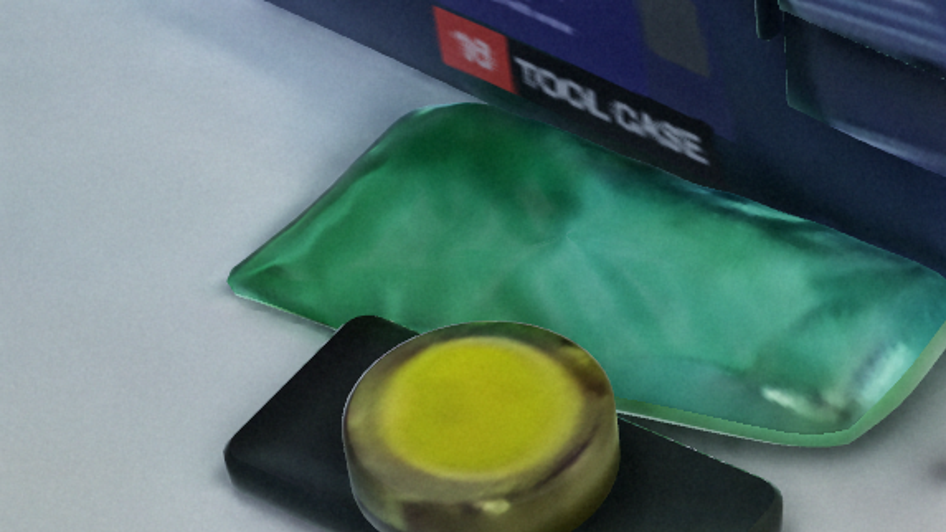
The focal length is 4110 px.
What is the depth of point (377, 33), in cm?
120.5
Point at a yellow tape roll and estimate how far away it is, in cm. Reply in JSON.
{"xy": [473, 438], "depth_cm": 105.2}
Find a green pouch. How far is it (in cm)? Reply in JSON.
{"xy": [819, 370], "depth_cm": 108.4}
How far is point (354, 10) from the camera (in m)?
1.204
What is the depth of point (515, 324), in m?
1.082
